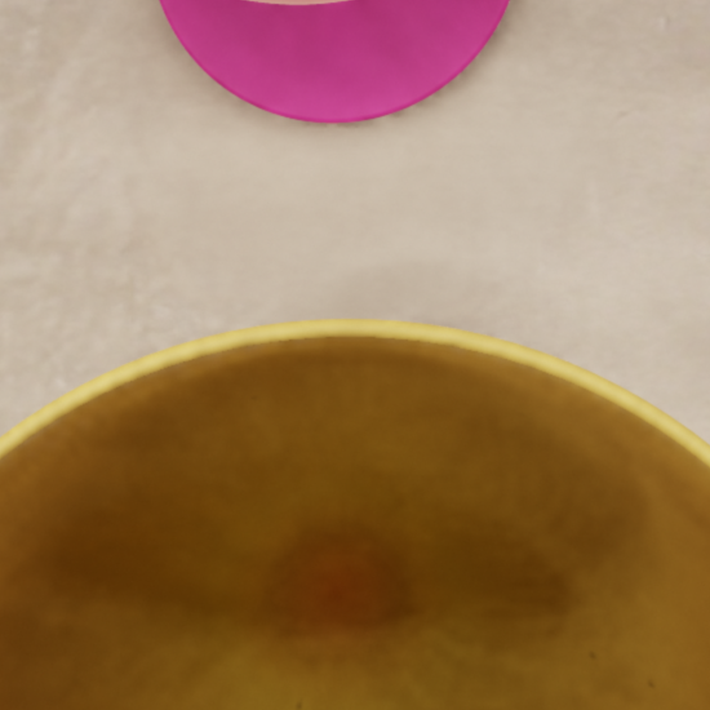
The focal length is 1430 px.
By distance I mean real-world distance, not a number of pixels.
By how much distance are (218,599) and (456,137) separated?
5.06 inches

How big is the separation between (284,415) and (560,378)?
0.078m

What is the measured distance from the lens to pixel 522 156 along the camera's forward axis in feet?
0.956

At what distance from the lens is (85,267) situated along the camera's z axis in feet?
0.964

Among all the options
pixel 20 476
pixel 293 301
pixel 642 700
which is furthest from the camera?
pixel 293 301

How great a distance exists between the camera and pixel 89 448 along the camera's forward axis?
0.146 meters

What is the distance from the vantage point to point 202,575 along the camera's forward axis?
0.194 meters

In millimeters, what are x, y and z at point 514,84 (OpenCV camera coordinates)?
(32, -55, 291)

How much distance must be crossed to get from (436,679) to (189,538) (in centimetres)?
4.0

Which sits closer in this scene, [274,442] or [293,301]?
[274,442]

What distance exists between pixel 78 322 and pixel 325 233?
5.4 cm

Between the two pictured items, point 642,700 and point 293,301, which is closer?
point 642,700

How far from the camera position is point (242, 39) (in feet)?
0.946

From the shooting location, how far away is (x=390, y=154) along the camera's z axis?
0.958 feet

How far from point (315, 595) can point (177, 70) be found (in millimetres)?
129

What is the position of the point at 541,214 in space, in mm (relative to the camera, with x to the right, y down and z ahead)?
(38, -28, 291)

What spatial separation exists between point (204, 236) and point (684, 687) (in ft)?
0.538

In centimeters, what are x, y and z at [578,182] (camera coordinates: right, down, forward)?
(4.5, -3.5, 29.1)

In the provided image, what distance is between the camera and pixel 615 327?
0.956 ft

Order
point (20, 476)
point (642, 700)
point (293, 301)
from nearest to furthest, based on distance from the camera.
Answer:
point (20, 476) → point (642, 700) → point (293, 301)

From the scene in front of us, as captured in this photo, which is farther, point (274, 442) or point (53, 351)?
point (53, 351)

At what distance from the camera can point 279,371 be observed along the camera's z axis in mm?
161

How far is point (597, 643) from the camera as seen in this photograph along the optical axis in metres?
0.175
